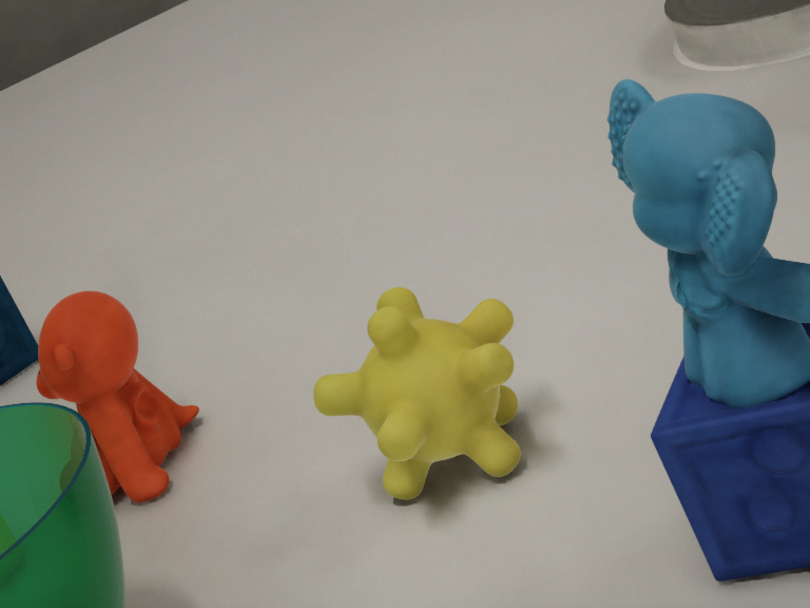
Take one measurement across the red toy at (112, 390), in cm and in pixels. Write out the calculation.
Actual size ≈ 7.6 cm
Edges: (53, 306), (162, 461)
Size in pixels = √((162 - 53)² + (461 - 306)²) = 189 px
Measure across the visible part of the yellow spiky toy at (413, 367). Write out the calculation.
Actual size ≈ 7.1 cm
Edges: (409, 290), (420, 491)
Size in pixels = √((420 - 409)² + (491 - 290)²) = 201 px
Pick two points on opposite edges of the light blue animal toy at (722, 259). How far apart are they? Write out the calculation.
Actual size ≈ 8.8 cm
Edges: (677, 95), (763, 403)
Size in pixels = √((763 - 677)² + (403 - 95)²) = 320 px
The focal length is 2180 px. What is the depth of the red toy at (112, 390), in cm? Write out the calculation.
Depth = focal length · actual size / size in pixels = 2180 · 7.6 / 189 = 87.7 cm
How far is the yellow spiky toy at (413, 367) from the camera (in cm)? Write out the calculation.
Depth = focal length · actual size / size in pixels = 2180 · 7.1 / 201 = 77.0 cm
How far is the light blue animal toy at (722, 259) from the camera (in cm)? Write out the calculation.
Depth = focal length · actual size / size in pixels = 2180 · 8.8 / 320 = 60.0 cm
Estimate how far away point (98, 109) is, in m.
1.436
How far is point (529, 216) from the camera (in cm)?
94.9
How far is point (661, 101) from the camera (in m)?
0.598
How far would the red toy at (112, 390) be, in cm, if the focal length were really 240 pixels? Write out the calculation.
Depth = focal length · actual size / size in pixels = 240 · 7.6 / 189 = 9.7 cm
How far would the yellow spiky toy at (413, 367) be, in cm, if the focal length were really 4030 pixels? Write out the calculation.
Depth = focal length · actual size / size in pixels = 4030 · 7.1 / 201 = 142.4 cm
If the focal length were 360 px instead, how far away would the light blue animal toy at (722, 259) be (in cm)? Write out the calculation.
Depth = focal length · actual size / size in pixels = 360 · 8.8 / 320 = 9.9 cm
